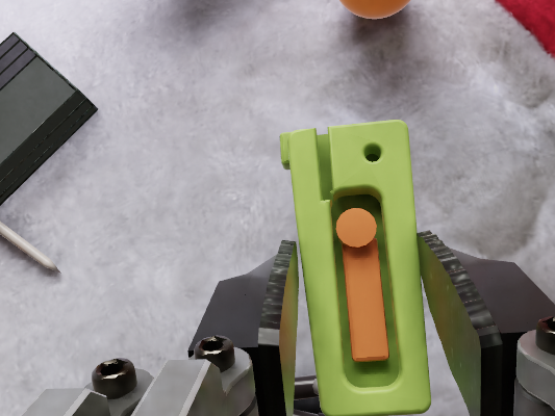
Is the smoky tray at (x=14, y=100) more than 0.1 m from where the picture was taken? Reply YES or NO. YES
The lime green toy at (x=332, y=180) is how far from the camera? approximately 0.132 m
Which is nearest the camera out of the surface at (x=406, y=321) and the surface at (x=483, y=405)? the surface at (x=483, y=405)
I'd like the distance from the camera to the surface at (x=408, y=325). approximately 0.120 m
Which is more close to camera, the surface at (x=420, y=255) or the surface at (x=302, y=385)? the surface at (x=420, y=255)
Distance of the smoky tray at (x=14, y=100) relative to the lime green toy at (x=332, y=180)? approximately 0.187 m
